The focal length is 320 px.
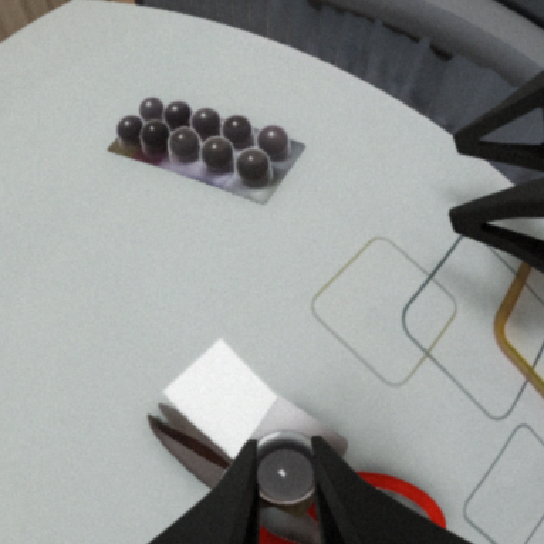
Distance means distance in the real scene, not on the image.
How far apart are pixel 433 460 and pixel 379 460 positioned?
0.032 metres

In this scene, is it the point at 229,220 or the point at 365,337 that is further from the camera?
the point at 229,220

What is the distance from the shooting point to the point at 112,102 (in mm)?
268

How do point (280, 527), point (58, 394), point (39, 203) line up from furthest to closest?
1. point (39, 203)
2. point (58, 394)
3. point (280, 527)

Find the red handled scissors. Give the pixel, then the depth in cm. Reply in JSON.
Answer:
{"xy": [189, 456], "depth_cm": 13.5}

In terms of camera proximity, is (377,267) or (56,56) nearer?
(377,267)

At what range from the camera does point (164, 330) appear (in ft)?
0.562

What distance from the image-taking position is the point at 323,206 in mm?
205

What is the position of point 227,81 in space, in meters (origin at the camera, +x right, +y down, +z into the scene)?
(-0.043, -0.183, 0.272)

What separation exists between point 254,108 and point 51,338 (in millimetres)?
234

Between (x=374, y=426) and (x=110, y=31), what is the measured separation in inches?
23.67

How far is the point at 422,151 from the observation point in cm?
23.0

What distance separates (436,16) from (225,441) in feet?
2.727

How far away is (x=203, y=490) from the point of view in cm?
13.5

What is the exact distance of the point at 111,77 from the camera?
0.294 meters

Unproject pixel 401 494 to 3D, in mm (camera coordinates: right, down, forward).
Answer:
(65, 112, 126)

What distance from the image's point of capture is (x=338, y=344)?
0.167 metres

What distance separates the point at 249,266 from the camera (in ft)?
0.615
